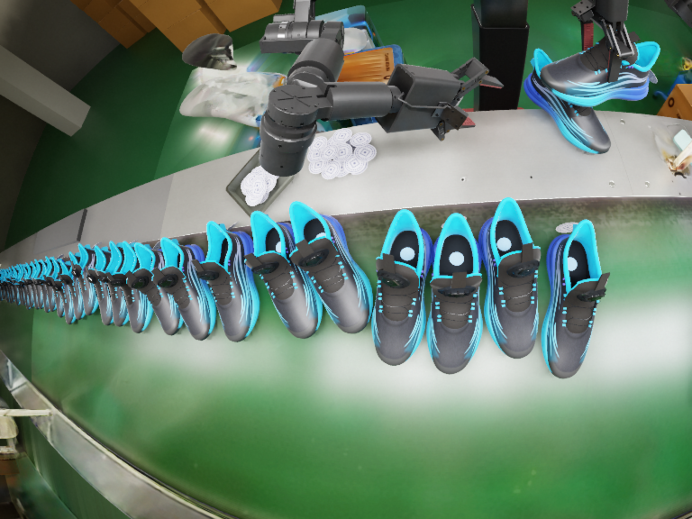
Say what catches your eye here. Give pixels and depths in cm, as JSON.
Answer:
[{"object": "shoe", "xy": [585, 77], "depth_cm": 35.9}]

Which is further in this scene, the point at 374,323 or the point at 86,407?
the point at 86,407

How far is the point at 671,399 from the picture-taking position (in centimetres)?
34.6

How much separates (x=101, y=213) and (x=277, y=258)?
1.093 metres

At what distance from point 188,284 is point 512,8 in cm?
112.3

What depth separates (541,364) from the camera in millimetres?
478

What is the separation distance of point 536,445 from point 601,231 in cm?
44.0

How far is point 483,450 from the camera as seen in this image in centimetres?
47.2

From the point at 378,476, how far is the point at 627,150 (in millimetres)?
908

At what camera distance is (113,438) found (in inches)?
30.40

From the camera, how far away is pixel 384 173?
2.206 feet

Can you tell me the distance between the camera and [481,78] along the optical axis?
380 mm

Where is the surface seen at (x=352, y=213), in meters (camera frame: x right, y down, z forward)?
(0.015, -0.100, 0.673)

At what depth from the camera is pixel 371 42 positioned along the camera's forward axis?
1163 millimetres

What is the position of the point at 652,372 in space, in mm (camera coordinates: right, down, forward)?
(614, 226, 383)

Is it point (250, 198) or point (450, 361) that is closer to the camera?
point (450, 361)

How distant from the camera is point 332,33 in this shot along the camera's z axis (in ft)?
1.478

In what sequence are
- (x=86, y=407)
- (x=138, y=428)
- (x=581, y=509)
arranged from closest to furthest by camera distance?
(x=581, y=509) < (x=138, y=428) < (x=86, y=407)
